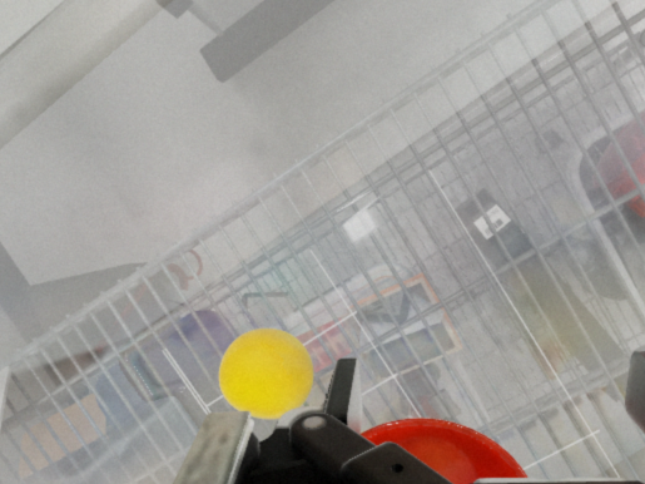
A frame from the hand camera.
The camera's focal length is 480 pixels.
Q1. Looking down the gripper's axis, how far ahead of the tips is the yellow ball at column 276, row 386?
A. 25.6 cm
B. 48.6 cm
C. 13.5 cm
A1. C.

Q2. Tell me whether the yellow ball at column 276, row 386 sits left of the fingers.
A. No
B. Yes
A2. B.

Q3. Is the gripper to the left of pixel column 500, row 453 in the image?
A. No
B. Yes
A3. B.

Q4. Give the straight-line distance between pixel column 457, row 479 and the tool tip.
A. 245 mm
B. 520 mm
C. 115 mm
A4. A.

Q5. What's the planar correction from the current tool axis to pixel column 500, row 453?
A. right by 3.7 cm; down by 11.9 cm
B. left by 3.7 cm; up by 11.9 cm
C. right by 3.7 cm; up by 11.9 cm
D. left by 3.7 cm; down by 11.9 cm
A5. A.

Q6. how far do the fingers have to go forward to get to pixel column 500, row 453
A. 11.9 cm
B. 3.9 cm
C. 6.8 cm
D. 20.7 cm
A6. A.

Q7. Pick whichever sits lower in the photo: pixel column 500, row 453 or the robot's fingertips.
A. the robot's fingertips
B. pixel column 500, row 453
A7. B.

